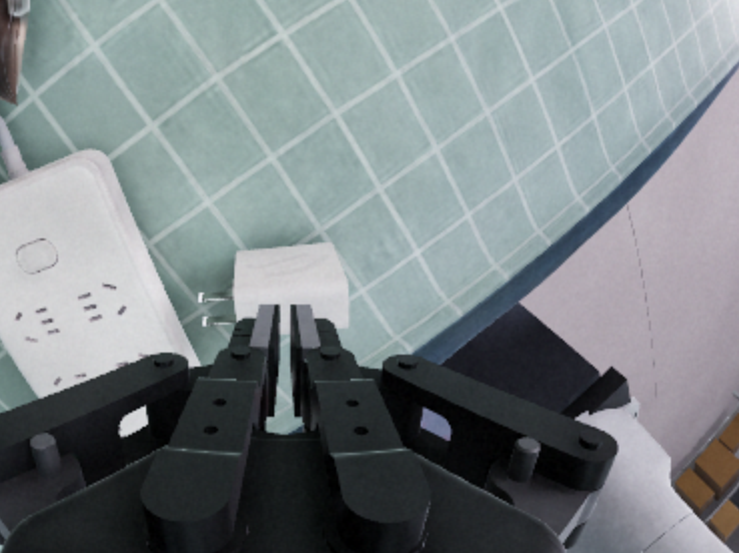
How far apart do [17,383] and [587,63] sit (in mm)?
417

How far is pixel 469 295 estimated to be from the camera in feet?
0.990

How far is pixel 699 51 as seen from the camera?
29.7 cm

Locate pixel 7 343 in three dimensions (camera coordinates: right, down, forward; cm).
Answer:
(-17.8, 4.0, 18.1)

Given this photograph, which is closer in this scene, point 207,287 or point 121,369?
point 121,369

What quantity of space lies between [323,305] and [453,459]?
11.4cm

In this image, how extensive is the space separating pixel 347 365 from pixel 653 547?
351 mm

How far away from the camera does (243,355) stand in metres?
0.107

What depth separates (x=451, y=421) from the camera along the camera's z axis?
96mm

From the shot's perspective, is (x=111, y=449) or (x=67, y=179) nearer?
(x=111, y=449)

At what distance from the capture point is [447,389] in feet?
0.330

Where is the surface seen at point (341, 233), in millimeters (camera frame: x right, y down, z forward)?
(-15, -23, 251)

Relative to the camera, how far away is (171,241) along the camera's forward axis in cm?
22.0

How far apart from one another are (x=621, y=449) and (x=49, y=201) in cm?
46.0

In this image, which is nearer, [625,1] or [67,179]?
[67,179]

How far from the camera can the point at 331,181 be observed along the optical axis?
23.6cm

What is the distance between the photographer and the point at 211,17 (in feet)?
0.590

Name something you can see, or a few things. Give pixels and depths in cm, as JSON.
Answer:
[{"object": "white power strip", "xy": [47, 255], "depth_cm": 17.1}]
